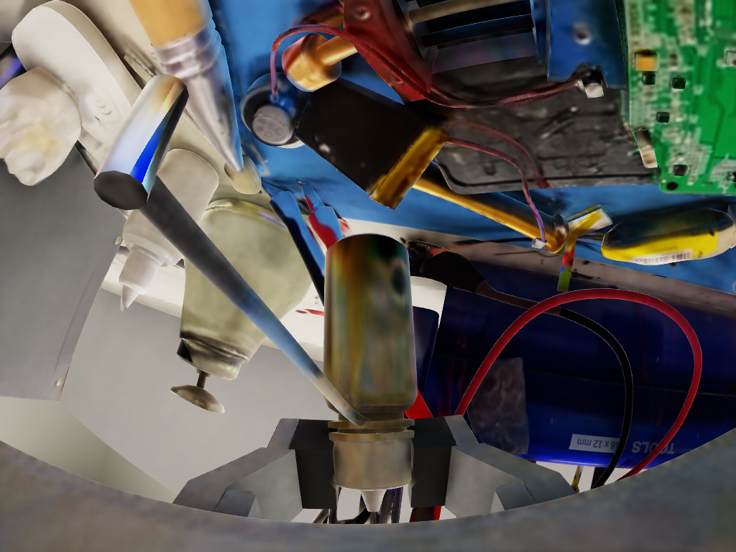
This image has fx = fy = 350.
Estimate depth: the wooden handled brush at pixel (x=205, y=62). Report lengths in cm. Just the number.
7.8
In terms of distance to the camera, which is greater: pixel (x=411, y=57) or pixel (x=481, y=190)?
pixel (x=481, y=190)
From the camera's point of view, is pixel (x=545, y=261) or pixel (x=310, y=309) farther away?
pixel (x=310, y=309)
